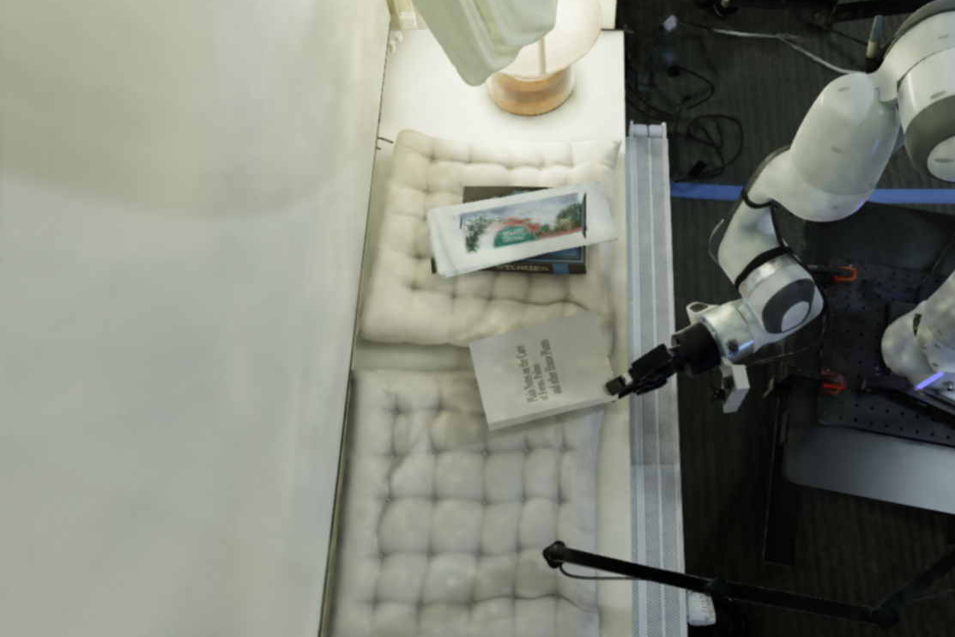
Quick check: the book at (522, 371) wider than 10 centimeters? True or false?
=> True
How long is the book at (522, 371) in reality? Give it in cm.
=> 20
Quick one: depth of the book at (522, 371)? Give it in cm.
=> 127
